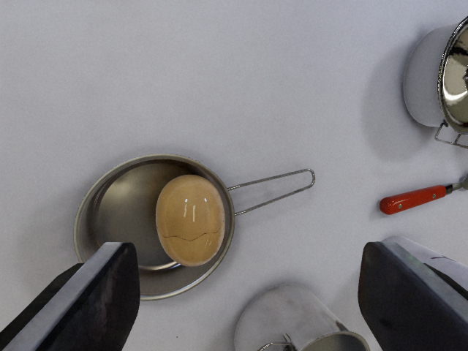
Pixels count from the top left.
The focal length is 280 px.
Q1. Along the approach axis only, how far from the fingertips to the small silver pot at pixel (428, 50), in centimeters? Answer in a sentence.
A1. Looking down the gripper's axis, the fingertips are behind the small silver pot at pixel (428, 50) by 18.3 cm.

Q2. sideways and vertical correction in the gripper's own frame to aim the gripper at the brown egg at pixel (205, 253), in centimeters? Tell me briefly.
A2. The gripper should go 2.2 cm left and 4.5 cm down.

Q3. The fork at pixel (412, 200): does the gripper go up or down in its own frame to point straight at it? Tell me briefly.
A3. It's down in the gripper's frame.

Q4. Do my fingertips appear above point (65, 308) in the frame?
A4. Yes.

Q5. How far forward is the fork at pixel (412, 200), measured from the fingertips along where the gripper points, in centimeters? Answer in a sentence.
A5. The approach depth from the fingertips to the fork at pixel (412, 200) is about 19.5 cm.

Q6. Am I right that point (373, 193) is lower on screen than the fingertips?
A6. No.

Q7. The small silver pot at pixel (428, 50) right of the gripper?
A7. Yes.

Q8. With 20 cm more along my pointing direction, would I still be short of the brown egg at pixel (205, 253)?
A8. No.

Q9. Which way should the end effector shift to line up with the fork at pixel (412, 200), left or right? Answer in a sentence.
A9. Relative to the gripper, the fork at pixel (412, 200) is on the right.

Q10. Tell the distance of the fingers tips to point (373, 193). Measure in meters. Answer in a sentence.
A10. From the end effector fingertips to point (373, 193) it is 0.239 m.

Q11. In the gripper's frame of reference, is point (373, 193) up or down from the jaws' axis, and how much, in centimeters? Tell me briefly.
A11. The gripper should go 4.2 cm down.

